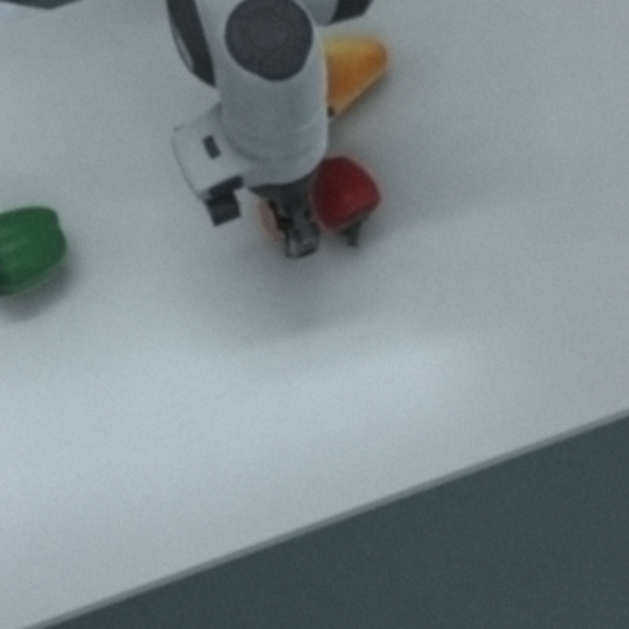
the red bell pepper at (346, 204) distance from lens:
1.52 m.
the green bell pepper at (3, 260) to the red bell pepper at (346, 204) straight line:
0.32 m.
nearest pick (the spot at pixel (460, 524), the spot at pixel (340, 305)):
The spot at pixel (340, 305).
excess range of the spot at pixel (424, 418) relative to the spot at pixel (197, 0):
0.20 m.
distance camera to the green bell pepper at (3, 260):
1.49 m.
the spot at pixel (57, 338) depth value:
1.54 m.
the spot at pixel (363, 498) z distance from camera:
1.48 m.
